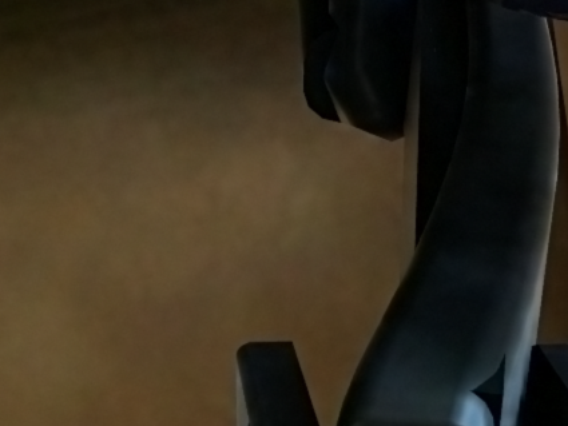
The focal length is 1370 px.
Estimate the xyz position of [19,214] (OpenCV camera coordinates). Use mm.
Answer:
(-120, 0, 619)

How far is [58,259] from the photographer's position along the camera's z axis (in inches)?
24.67

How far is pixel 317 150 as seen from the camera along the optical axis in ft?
2.003

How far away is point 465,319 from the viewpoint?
14.2cm

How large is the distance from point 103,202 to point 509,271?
475mm

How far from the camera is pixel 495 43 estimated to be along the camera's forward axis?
245mm

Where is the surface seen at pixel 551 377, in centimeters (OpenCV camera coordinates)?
(3.1, 1.9, 16.2)

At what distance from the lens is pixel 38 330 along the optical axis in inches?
25.15

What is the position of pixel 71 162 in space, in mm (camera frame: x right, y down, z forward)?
(-95, -23, 611)

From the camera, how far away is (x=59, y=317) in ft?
2.087

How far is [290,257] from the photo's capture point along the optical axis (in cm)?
62.7

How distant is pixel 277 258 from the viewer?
2.056 feet

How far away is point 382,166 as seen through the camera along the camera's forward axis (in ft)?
2.015
